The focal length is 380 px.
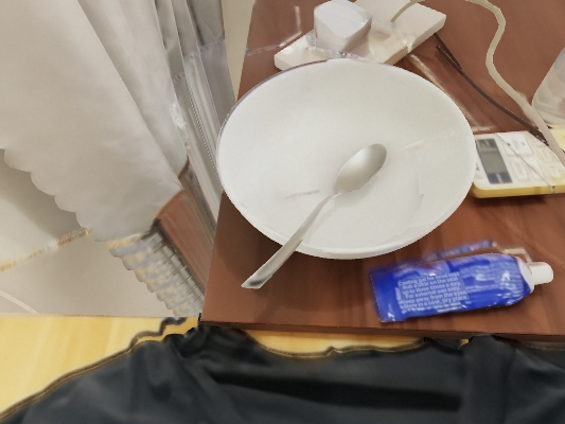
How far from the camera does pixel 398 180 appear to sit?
0.310 metres

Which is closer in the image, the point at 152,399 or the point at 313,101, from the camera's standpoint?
the point at 152,399

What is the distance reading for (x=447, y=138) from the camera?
0.926ft

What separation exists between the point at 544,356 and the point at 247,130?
0.263m

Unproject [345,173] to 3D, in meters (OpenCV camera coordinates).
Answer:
(0.052, -0.032, 0.318)

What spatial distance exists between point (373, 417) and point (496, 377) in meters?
0.084

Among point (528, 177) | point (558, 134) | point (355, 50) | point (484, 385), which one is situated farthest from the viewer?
point (355, 50)

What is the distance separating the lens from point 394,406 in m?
0.253

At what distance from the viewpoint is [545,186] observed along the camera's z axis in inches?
11.75

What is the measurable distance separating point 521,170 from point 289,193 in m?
0.181

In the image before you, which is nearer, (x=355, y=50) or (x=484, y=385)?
(x=484, y=385)

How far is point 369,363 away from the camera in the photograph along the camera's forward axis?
0.265 m

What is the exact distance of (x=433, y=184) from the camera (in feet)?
0.931

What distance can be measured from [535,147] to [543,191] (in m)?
0.038

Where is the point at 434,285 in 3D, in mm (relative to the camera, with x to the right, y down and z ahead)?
(105, 51, 270)

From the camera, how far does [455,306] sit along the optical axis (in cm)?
26.2

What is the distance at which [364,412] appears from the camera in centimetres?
25.2
